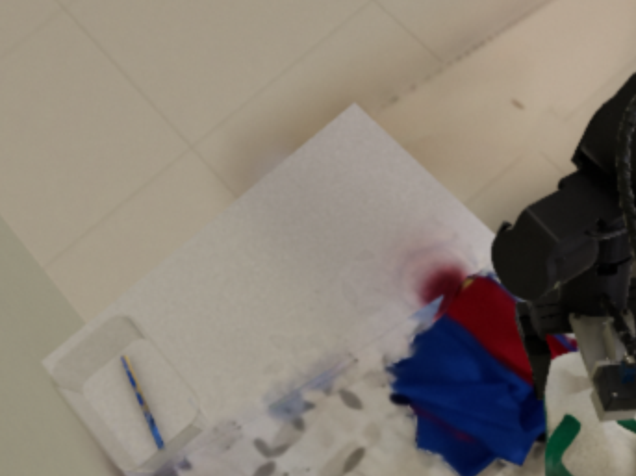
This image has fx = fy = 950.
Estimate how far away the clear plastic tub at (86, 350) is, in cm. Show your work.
Physical span ≈ 15.5 cm
Opposite edges: (81, 340), (174, 453)
Span in the image = √((174 − 81)² + (453 − 340)²) = 146 px
Distance from the camera = focal length × physical span / span in the image = 950 × 15.5 / 146 = 100.9 cm
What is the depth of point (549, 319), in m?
0.784
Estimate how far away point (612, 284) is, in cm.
75.9
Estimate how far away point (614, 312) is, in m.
0.746
